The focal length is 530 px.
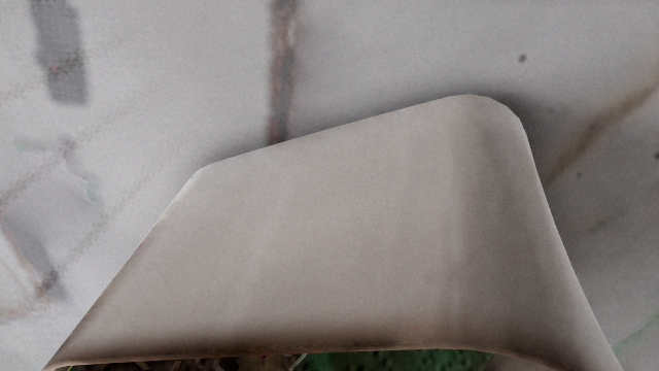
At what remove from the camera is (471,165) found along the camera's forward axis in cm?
11.2

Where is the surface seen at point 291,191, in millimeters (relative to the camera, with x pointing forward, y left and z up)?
(127, 9, -1)

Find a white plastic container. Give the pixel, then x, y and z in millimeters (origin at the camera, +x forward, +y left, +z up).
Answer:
[383, 208], at (107, -11, -5)

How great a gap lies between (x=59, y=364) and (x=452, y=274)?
7.8 cm

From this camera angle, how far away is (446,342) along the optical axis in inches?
2.92

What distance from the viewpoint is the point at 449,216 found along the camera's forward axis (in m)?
0.098

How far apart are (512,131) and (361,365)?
0.069m

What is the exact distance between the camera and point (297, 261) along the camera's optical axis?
0.335 ft

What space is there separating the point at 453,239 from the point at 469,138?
0.036 m

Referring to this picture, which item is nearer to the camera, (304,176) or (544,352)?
(544,352)

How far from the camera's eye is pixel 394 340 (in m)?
0.077

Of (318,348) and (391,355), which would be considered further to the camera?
(391,355)

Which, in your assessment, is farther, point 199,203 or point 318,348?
point 199,203

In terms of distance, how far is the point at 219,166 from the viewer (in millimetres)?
157

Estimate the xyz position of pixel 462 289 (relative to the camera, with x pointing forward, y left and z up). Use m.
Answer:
(0.082, -0.021, -0.016)

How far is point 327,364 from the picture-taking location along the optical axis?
0.128 metres

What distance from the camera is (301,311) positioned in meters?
0.089

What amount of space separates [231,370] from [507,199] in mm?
82
